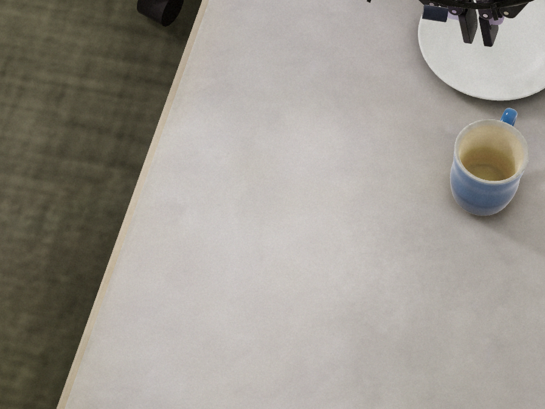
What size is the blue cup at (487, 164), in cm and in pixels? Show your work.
Real span ≈ 8.0 cm
Edge pixels: (474, 121), (502, 209)
Span in pixels = √((502 - 474)² + (209 - 121)²) = 92 px
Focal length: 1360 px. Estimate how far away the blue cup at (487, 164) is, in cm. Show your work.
Depth = focal length · real span / span in pixels = 1360 · 8.0 / 92 = 118.3 cm
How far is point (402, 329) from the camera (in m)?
1.125
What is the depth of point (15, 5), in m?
1.838
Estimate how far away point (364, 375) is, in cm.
110.4
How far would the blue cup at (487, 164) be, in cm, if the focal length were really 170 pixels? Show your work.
Depth = focal length · real span / span in pixels = 170 · 8.0 / 92 = 14.8 cm
